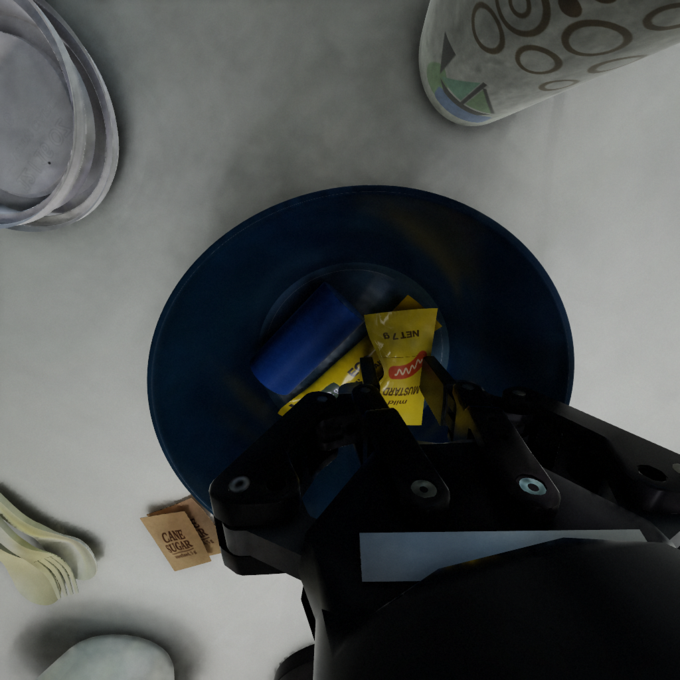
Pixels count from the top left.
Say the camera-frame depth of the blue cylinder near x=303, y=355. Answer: Depth: 15.1 centimetres.
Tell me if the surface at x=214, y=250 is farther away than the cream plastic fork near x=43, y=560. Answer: No.
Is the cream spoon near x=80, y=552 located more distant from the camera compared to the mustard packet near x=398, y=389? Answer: Yes.
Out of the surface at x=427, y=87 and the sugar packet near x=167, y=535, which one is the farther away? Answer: the sugar packet near x=167, y=535
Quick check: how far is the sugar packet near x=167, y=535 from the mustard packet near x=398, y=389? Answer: About 20.5 centimetres.
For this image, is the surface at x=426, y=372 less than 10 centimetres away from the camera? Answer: No.
